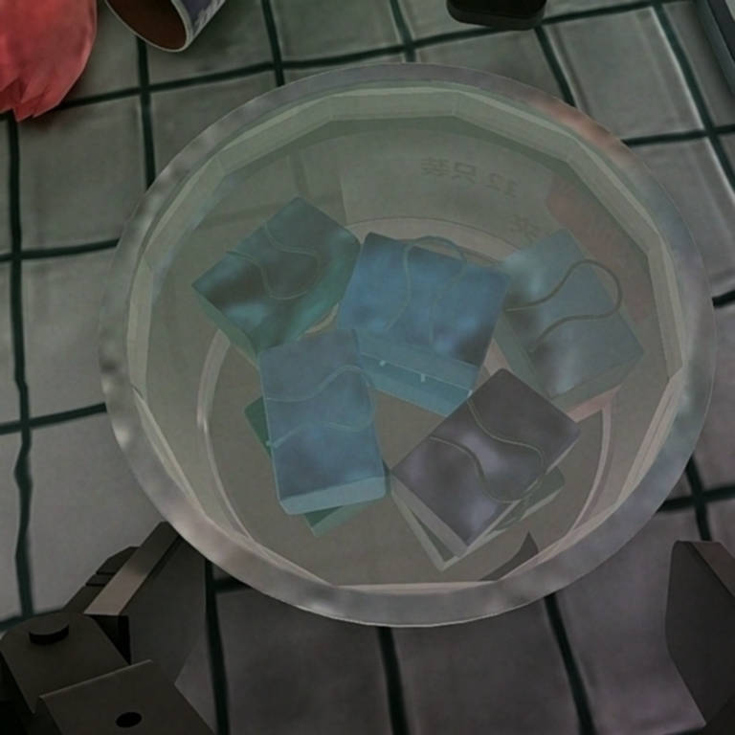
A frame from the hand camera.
Which object has the greater depth, the point at (222, 640) or the point at (241, 124)? Answer: The point at (222, 640).
Farther one, the point at (666, 225) or the point at (207, 622)? Answer: The point at (207, 622).
So how far away from us is the point at (671, 525) in this picture? Answer: ~17.8cm.
Assess if the point at (38, 278) is at a larger distance from the camera than the point at (706, 617). Answer: Yep.
